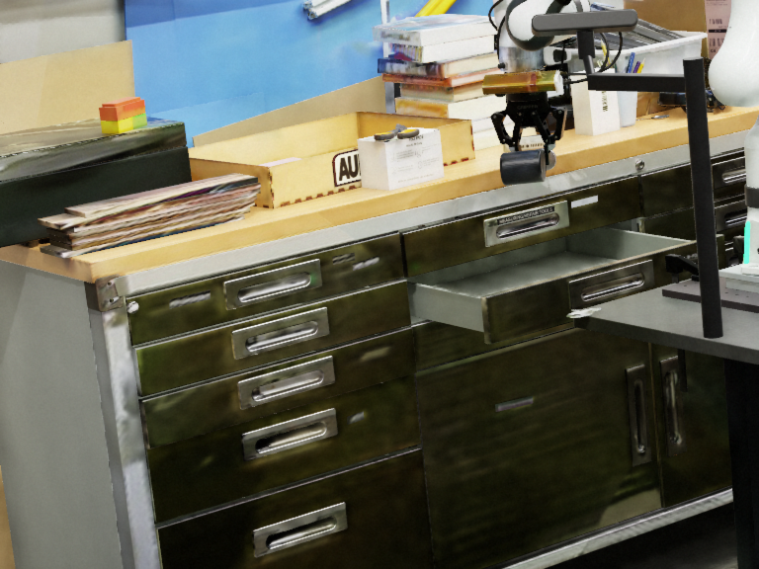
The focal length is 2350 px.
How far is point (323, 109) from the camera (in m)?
5.119
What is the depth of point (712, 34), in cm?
494.8
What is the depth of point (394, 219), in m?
4.307
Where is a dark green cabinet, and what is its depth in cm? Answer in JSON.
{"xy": [523, 406], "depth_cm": 453.9}
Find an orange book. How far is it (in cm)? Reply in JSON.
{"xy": [463, 78], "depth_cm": 462.8}
